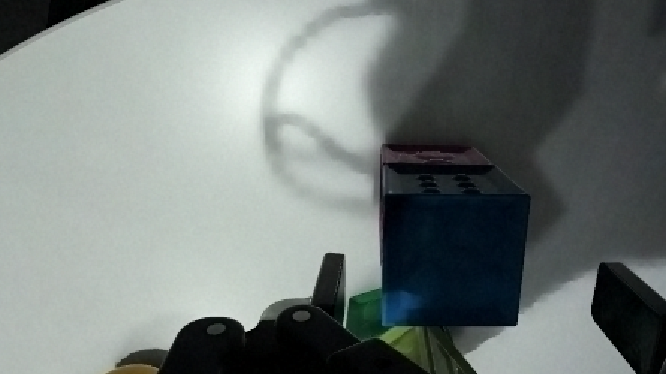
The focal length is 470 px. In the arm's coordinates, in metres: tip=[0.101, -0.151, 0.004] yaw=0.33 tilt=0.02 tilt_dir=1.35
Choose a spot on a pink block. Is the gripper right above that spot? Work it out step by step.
Pink block: at (427, 154)
Where the gripper would land: (461, 258)
Offset right in the image ≈ -0.006 m
Offset up in the image ≈ 0.023 m
Image right, in the arm's axes = (cos(yaw), sin(yaw)) = (cos(0.33), sin(0.33)) = (0.946, 0.324)
Image up, in the arm's axes = (-sin(yaw), cos(yaw)) = (-0.324, 0.946)
Move = offset right × image right + offset up × image up = -0.006 × (0.946, 0.324) + 0.023 × (-0.324, 0.946) = (-0.013, 0.020) m
Target = tip + move = (0.101, -0.151) + (-0.013, 0.020) = (0.088, -0.131) m
Distance to move = √((-0.013)² + 0.020²) = 0.024 m
Lined up (within 0.02 m)? 0.024 ≥ 0.02, so no
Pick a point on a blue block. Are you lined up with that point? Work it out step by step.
Blue block: at (466, 228)
Where the gripper would land: (461, 258)
Offset right in the image ≈ 0.001 m
Offset up in the image ≈ 0.012 m
Image right, in the arm's axes = (cos(yaw), sin(yaw)) = (cos(0.33), sin(0.33)) = (0.946, 0.324)
Image up, in the arm's axes = (-sin(yaw), cos(yaw)) = (-0.324, 0.946)
Move = offset right × image right + offset up × image up = 0.001 × (0.946, 0.324) + 0.012 × (-0.324, 0.946) = (-0.003, 0.012) m
Target = tip + move = (0.101, -0.151) + (-0.003, 0.012) = (0.098, -0.139) m
Distance to move = √((-0.003)² + 0.012²) = 0.012 m
Lined up (within 0.02 m)? 0.012 < 0.02, so yes
